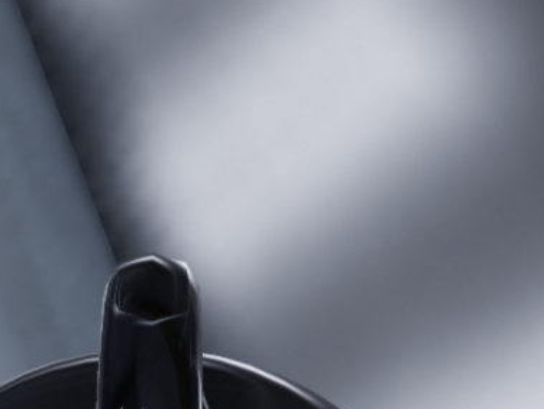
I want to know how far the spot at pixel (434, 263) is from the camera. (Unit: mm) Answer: 238
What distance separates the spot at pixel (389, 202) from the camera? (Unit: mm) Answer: 243
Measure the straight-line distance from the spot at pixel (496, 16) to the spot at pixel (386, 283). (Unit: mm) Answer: 50
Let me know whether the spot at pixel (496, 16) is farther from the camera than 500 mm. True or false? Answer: false
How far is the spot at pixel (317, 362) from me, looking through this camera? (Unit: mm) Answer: 245
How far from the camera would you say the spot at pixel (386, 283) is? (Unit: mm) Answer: 241
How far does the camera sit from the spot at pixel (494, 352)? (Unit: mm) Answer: 232
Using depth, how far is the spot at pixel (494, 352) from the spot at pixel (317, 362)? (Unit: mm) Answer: 32
